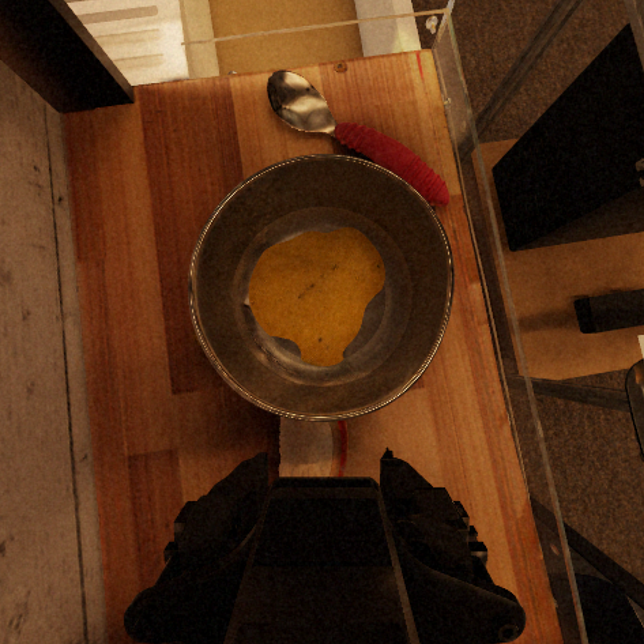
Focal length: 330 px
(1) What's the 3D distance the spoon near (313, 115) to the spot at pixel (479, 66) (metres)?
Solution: 0.856
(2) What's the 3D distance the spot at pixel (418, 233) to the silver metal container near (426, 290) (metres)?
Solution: 0.028
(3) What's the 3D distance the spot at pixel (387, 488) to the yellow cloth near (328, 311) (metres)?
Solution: 0.095
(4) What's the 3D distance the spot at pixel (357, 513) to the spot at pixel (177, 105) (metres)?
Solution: 0.251
